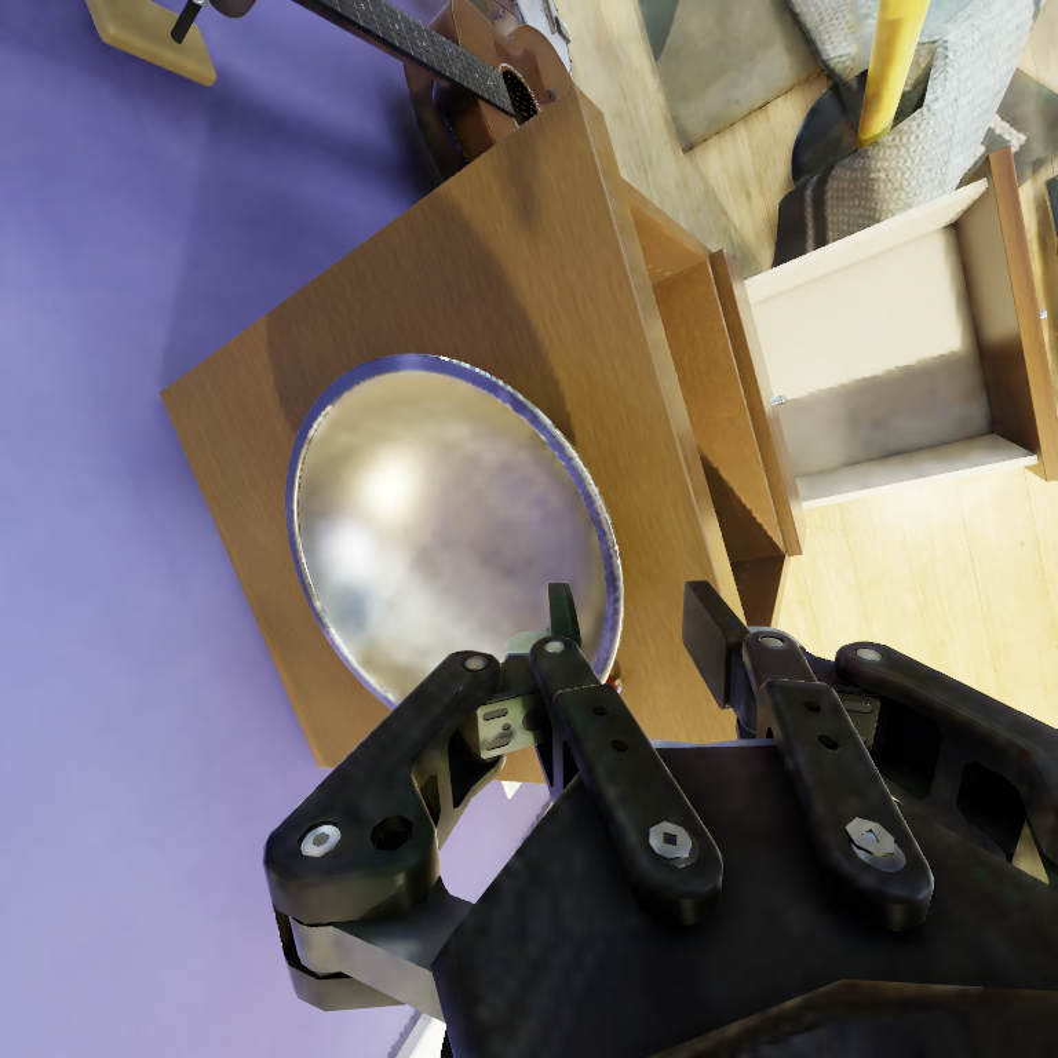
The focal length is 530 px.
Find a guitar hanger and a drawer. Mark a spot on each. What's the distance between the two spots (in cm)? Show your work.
Guitar hanger: at (148, 40), depth: about 49.5 cm
Drawer: at (739, 339), depth: about 58.1 cm
Gap across the image: about 63.7 cm
Depth gap = 58.1 - 49.5 = 8.6 cm
Straight-line distance = sqrt(gap across the image^2 + depth gap^2) = sqrt(63.7^2 + 8.6^2) = 64.3 cm
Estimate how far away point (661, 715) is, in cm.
30.7
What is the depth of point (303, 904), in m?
0.07
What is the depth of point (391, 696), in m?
0.30
